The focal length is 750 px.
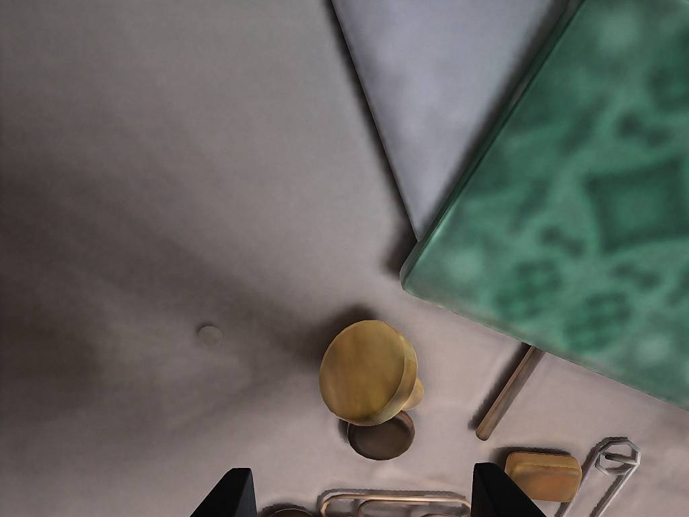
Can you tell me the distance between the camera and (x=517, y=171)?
112 millimetres

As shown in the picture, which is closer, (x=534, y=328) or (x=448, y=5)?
(x=448, y=5)

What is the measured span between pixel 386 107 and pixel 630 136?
3.5 cm

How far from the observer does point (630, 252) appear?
118 mm

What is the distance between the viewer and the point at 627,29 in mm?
101

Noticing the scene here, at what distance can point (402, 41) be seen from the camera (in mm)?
107

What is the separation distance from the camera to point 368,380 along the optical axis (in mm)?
123

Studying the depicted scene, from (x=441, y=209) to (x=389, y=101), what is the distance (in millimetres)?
19

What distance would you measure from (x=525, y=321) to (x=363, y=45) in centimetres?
5.2

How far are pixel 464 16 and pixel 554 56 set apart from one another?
1.4 centimetres

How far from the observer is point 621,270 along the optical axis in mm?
120

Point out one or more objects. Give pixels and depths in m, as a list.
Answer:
- stray paper clip (389, 500): 0.150 m
- safety pin (605, 446): 0.144 m
- brass-colored knob (374, 390): 0.121 m
- brown matchstick (492, 424): 0.140 m

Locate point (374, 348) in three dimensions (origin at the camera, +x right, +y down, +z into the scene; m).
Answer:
(0.005, 0.015, 0.124)

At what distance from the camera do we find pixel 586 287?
0.399 ft

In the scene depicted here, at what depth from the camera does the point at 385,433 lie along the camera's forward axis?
140mm

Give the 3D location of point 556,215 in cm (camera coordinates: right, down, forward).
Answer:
(3.2, -0.7, 11.5)
